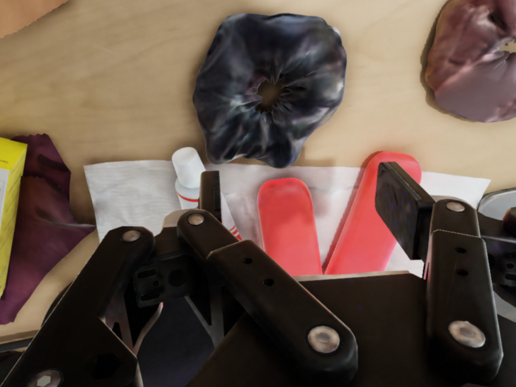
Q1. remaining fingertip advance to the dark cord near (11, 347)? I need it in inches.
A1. Something like 4.0 inches.

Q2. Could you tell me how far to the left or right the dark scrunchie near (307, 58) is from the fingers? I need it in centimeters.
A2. Just about 1.6 centimeters to the right.

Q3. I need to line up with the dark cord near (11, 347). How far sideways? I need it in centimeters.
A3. 20.0 centimeters to the left.

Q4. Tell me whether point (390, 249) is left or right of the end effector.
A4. Hmm, right.

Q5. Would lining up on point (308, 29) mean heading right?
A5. Yes

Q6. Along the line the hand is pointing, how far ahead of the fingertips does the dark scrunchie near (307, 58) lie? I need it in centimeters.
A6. It's 7.4 centimeters.

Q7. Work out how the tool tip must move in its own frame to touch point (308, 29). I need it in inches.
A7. You'd move 0.7 inches to the right, 2.1 inches up and 3.2 inches forward.

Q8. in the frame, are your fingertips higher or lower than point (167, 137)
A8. In the frame, the fingertips appear lower than point (167, 137).

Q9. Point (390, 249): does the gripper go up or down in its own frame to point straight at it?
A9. In the gripper's own frame, pointing straight at point (390, 249) requires the gripper to move down.

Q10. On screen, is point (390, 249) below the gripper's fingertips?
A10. Yes.

